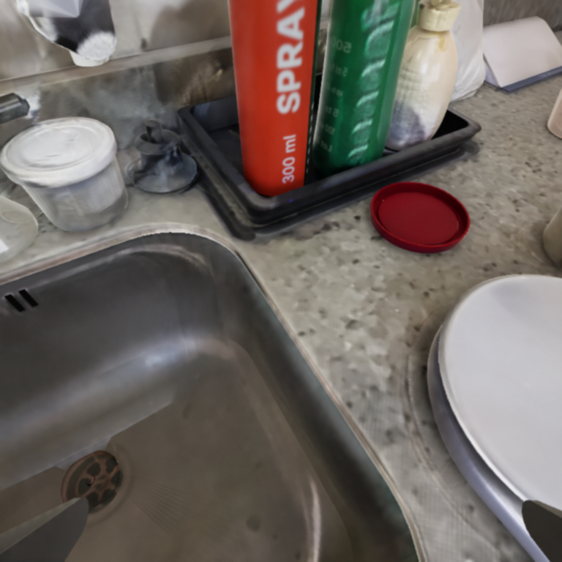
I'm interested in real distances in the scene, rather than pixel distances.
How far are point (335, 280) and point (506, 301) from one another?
108mm

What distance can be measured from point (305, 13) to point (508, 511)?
27.5 cm

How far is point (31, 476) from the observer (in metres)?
0.370

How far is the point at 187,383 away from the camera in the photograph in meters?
0.426

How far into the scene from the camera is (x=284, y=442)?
37.4cm

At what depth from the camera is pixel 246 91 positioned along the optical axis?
9.43 inches

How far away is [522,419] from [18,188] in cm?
41.9

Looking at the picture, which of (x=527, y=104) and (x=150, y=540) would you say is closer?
(x=150, y=540)

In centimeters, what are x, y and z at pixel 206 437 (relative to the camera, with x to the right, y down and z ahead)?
(-8.2, 17.2, 39.3)

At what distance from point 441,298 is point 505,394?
0.089 meters

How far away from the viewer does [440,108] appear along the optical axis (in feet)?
1.057

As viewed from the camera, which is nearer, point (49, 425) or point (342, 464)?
point (342, 464)

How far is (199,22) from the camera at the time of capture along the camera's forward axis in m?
0.347

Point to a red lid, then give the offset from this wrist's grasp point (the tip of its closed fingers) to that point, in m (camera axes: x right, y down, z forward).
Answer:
(403, 221), offset (0.098, -0.102, 0.210)

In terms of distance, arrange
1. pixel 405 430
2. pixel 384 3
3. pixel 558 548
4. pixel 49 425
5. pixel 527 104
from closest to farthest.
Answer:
1. pixel 558 548
2. pixel 405 430
3. pixel 384 3
4. pixel 49 425
5. pixel 527 104

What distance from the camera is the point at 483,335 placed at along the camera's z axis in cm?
19.8

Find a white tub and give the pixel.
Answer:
(89, 200)

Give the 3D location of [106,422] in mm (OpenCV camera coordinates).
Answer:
(-195, 158, 398)

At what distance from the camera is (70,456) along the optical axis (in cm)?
38.4
